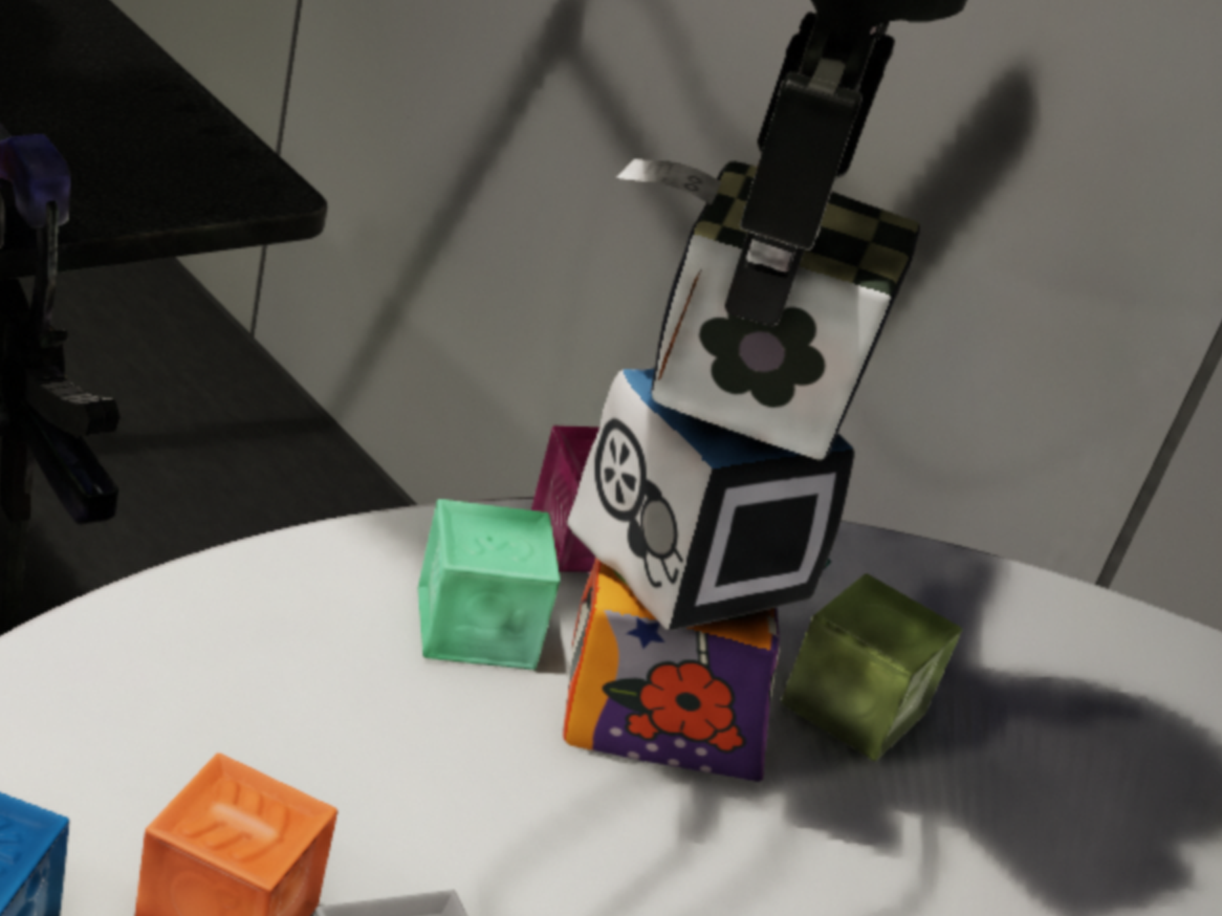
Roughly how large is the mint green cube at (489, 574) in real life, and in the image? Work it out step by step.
Actual size: about 7.4 cm
Edge pixels: (479, 663), (498, 507)
Apparent size = sqrt((498 - 479)^2 + (663 - 507)^2) = 157 px
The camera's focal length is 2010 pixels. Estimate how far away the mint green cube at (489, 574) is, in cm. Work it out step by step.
Depth = focal length * actual size / apparent size = 2010 * 7.4 / 157 = 94.7 cm
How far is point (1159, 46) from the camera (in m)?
1.402
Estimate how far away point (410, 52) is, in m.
2.148
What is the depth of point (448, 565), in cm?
89.5
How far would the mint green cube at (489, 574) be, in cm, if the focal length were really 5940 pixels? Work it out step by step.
Depth = focal length * actual size / apparent size = 5940 * 7.4 / 157 = 280.0 cm
